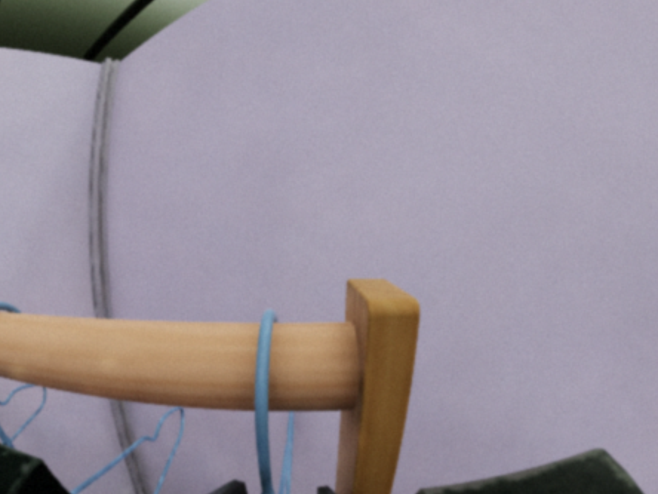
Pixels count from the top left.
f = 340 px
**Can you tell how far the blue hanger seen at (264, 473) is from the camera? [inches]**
3.3 in

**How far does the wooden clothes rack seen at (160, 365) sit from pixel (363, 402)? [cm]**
6.0 cm

